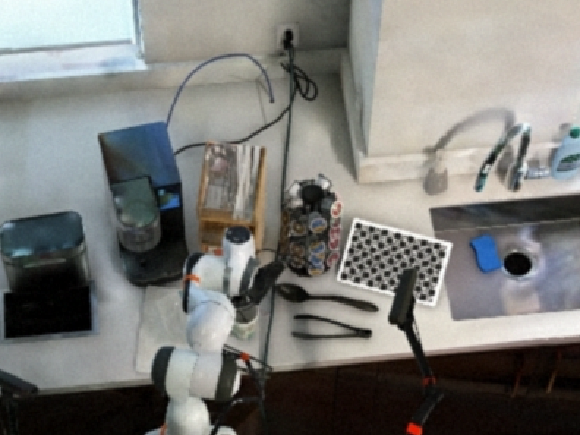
how far away is the small bin at column 44, row 243 from the camera in this shot
Tell me briefly. -> I'd estimate 4.45 m.
Report the point-to-point distance between the small bin at column 44, row 243 and the surface at column 73, row 290. Tell me briefly. -> About 0.25 m apart.
How far does the camera sit from the checkered calibration board at column 380, row 252? Tell me briefly. -> Maybe 4.67 m.
